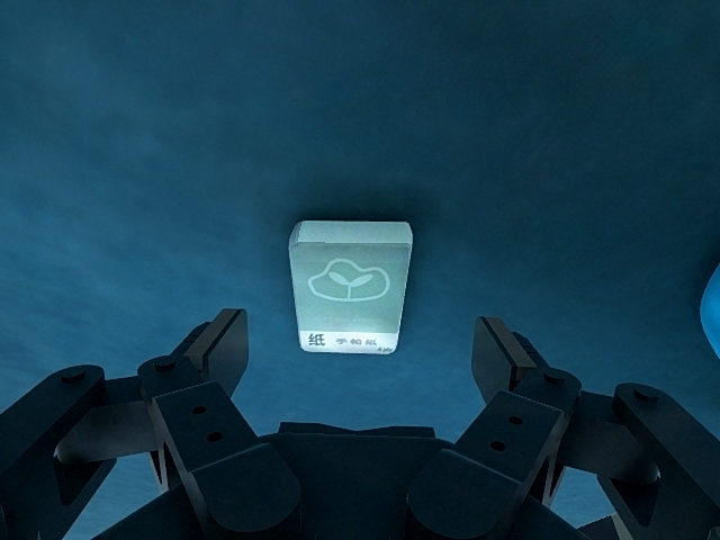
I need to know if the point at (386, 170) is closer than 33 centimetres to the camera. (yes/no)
yes
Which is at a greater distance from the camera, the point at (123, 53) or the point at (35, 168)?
the point at (35, 168)
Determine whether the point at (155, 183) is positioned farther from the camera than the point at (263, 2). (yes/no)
yes
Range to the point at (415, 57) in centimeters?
16.0 centimetres
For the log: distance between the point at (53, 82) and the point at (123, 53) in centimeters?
3.3 centimetres
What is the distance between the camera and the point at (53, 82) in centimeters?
16.9 centimetres
